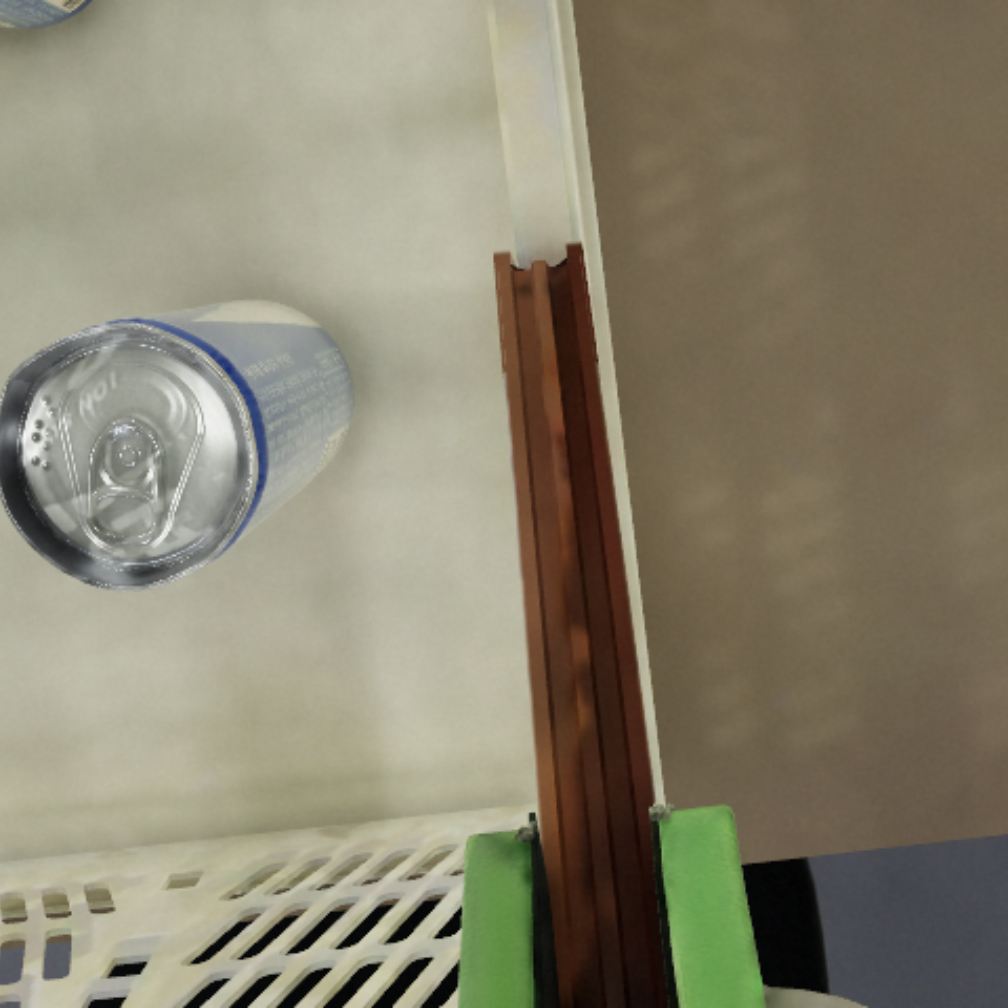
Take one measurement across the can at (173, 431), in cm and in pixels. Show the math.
True size ≈ 4.7 cm
Edge pixels: (117, 319), (230, 545)
Size in the image = sqrt((230 - 117)^2 + (545 - 319)^2) = 253 px
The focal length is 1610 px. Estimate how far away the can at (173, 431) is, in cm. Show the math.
Distance from the camera = focal length * true size / size in the image = 1610 * 4.7 / 253 = 29.9 cm
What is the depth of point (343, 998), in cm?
91.8
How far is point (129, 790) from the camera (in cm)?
45.4
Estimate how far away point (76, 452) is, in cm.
31.0
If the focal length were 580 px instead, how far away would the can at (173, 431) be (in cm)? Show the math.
Distance from the camera = focal length * true size / size in the image = 580 * 4.7 / 253 = 10.8 cm
